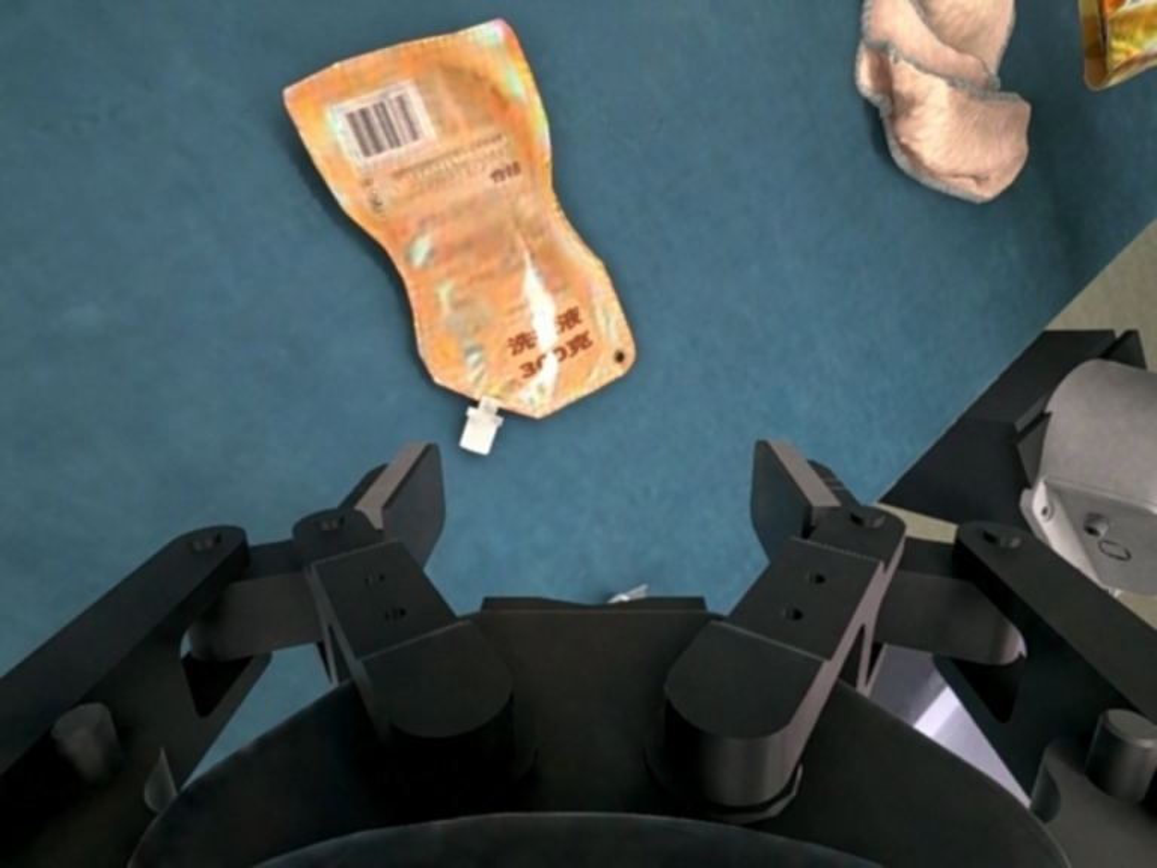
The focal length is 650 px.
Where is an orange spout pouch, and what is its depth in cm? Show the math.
Position in the image: (488, 314)
Edges: (388, 48), (566, 403)
Apparent span = sqrt((566 - 388)**2 + (403 - 48)**2) = 397 px
Real span ~ 17.7 cm
Depth = focal length * real span / apparent span = 650 * 17.7 / 397 = 29.0 cm
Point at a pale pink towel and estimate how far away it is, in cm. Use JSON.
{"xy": [925, 85], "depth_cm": 38.1}
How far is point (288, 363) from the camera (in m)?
0.300
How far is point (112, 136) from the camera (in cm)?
26.3
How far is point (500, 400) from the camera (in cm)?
33.0
